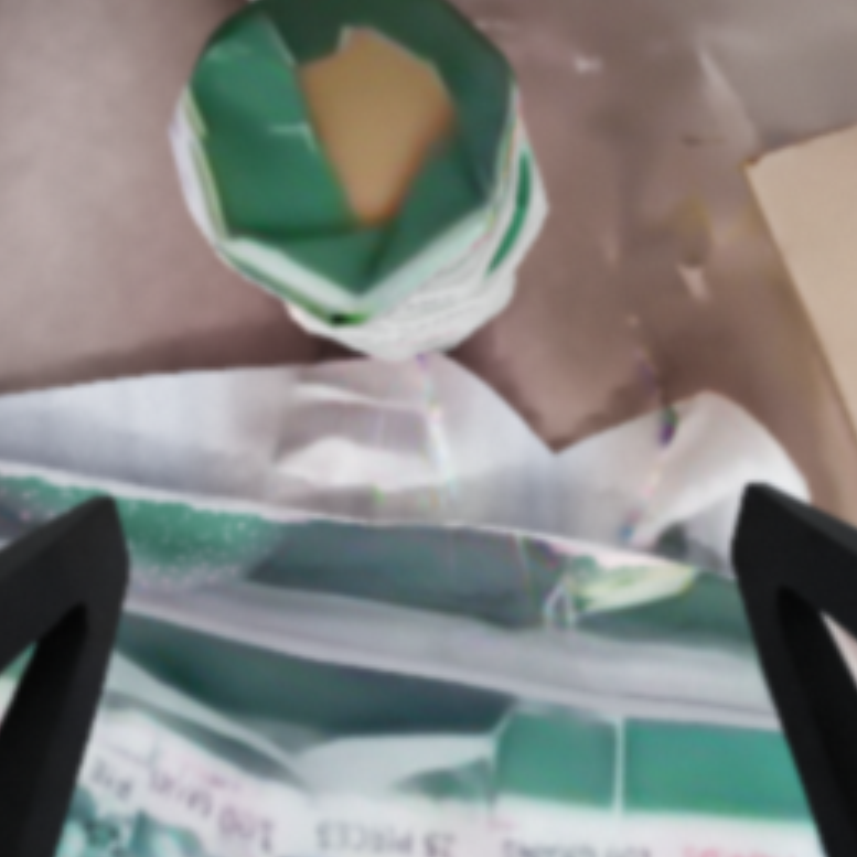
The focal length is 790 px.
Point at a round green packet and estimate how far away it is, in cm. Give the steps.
Location: (362, 120)
Edge pixels: (212, 242), (483, 31)
Size in the image = √((483 - 212)² + (242 - 31)²) = 343 px
True size ≈ 9.6 cm
Distance = focal length × true size / size in the image = 790 × 9.6 / 343 = 22.1 cm
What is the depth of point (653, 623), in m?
0.285
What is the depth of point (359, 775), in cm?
24.3
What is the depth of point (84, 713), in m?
0.100
